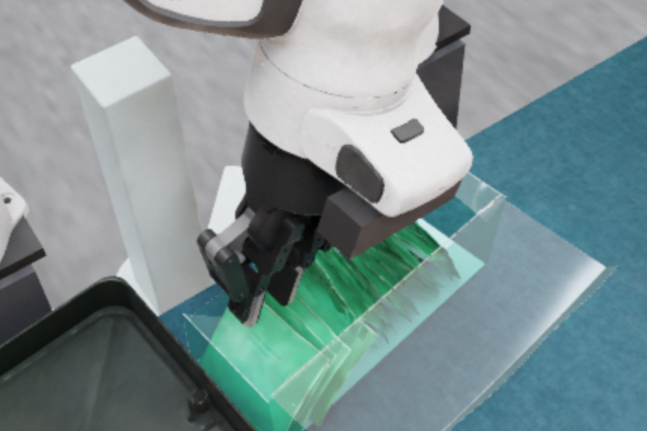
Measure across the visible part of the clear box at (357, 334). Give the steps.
True span ≈ 25.2 cm
Endpoints: (259, 426), (505, 197)
Span in pixels = √((505 − 259)² + (426 − 197)²) = 336 px
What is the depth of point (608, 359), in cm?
69.8
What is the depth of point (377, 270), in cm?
68.4
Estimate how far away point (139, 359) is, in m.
0.726
